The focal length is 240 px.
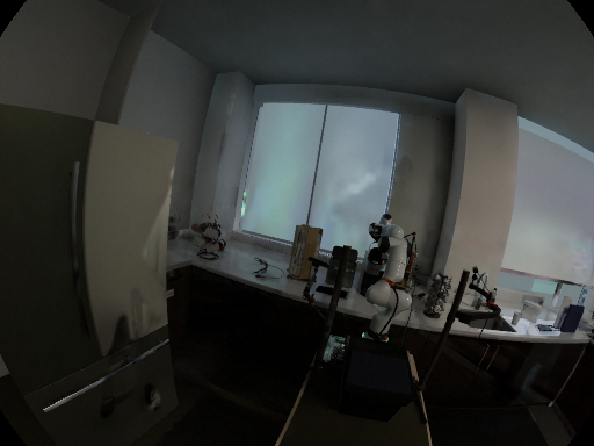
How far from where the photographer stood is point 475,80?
152.0cm

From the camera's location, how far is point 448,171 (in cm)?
221.8

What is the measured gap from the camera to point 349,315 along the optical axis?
5.331ft

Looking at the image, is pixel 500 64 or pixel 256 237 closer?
pixel 500 64

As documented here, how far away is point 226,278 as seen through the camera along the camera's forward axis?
193.1cm

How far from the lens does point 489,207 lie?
1.744 meters

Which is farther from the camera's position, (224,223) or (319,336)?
(224,223)

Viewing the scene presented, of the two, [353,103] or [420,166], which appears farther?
[353,103]

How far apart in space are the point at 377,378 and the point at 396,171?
2.149 meters

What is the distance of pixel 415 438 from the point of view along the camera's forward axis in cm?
60.6

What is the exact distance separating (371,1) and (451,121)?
1.676 m

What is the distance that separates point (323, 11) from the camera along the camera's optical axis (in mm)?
1256

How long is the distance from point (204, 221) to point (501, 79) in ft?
11.268

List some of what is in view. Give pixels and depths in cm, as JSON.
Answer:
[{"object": "wooden cup dispenser", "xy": [311, 244], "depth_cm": 200.2}]

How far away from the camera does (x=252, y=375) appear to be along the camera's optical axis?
1.812 meters

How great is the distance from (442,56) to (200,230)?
2.674 meters

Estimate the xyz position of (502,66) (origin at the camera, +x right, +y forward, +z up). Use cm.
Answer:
(165.9, 113.8, 125.7)

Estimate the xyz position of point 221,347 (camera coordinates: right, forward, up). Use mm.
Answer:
(-759, 2110, -1246)
